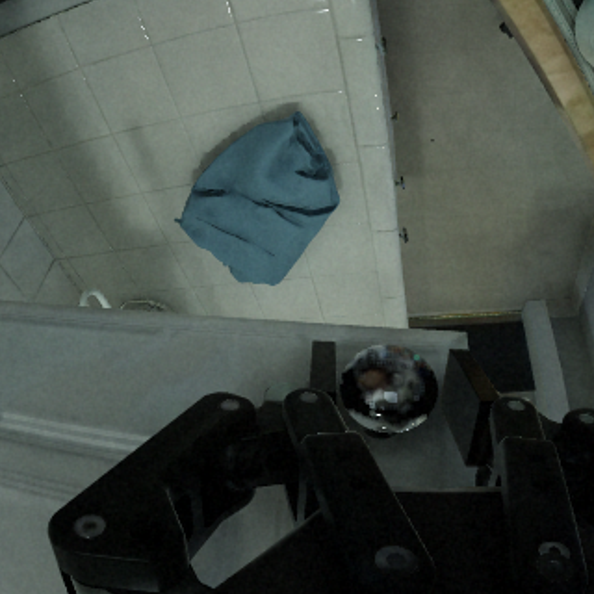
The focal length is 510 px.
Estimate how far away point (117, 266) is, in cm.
87.4
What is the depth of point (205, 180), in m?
0.648
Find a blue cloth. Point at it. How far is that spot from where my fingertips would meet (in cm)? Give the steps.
Where the fingertips would meet: at (389, 370), depth ≈ 16.7 cm
Blue cloth: at (247, 180), depth ≈ 63.5 cm
Ahead = object depth - fingertip depth = 63.5 - 16.7 = 46.8 cm
Right of the fingertips ≈ -11.5 cm
Down from the fingertips ≈ -18.4 cm
Total distance = √(ahead² + right² + down²) = √(46.8² + (-11.5)² + (-18.4)²) = 51.6 cm
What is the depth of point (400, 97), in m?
1.520
